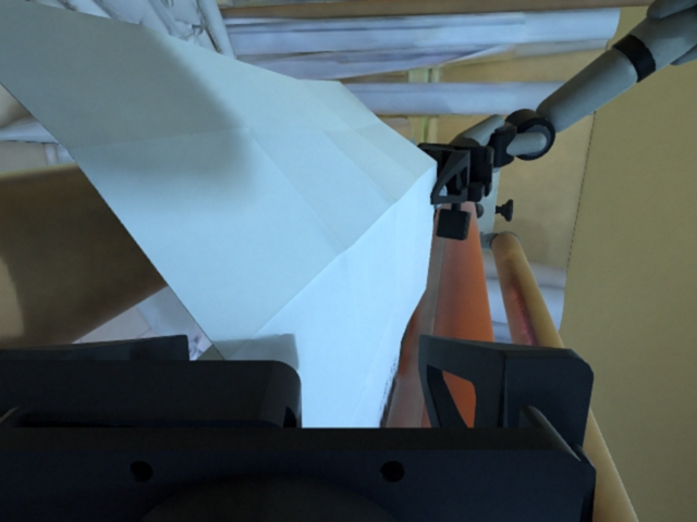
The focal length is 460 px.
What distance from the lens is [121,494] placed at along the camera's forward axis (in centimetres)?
7.3

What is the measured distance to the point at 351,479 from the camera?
0.07 metres

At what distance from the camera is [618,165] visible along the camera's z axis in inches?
65.23

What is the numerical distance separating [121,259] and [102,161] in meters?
0.08

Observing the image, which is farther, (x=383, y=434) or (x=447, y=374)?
(x=447, y=374)

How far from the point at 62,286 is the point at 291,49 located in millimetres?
1656

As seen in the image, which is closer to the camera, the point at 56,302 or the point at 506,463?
the point at 506,463

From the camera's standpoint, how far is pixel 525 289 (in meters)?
1.06

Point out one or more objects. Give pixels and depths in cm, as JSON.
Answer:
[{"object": "brown tube", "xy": [529, 305], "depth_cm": 97.5}, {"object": "white sheet", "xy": [190, 141], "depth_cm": 19.8}]

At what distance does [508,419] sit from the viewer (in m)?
0.10

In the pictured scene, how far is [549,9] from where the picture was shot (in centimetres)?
136.9

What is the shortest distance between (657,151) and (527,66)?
526mm

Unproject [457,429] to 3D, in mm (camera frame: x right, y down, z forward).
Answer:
(18, 28, 78)

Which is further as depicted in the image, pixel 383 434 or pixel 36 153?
pixel 36 153

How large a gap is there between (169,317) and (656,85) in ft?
5.82

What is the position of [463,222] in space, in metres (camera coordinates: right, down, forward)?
(0.162, -0.055, 0.659)

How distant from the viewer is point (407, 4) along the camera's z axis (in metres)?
1.43

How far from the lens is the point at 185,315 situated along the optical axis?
62.68 inches
